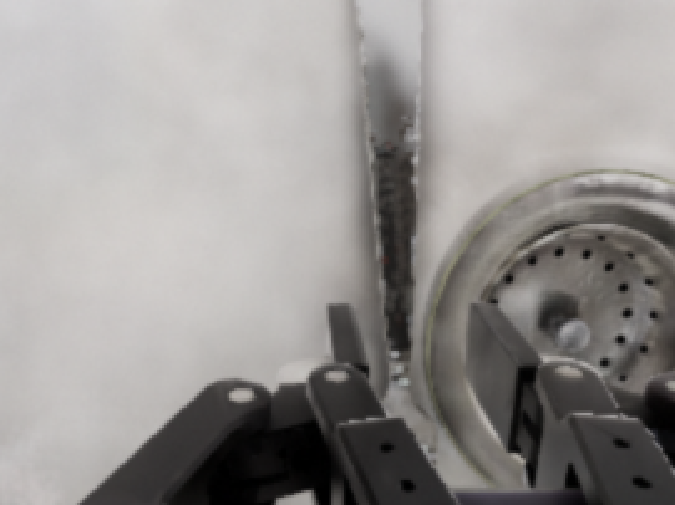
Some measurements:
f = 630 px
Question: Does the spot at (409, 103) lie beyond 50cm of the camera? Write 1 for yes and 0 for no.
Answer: 0

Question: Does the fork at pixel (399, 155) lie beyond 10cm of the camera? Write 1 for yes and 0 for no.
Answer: 1

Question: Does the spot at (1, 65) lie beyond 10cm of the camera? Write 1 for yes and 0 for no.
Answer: 1

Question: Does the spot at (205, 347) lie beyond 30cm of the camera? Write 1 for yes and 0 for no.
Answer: 0

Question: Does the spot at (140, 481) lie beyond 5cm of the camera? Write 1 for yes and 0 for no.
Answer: 1

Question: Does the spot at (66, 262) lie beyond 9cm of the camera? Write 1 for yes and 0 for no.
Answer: 1

